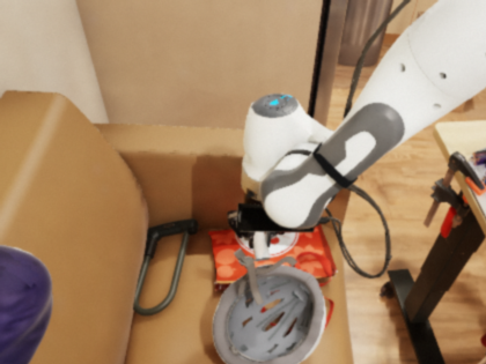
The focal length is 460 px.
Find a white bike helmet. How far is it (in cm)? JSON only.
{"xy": [273, 350], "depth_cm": 98.3}
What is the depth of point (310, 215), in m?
0.651
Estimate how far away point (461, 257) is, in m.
1.225
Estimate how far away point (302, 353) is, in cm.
90.9
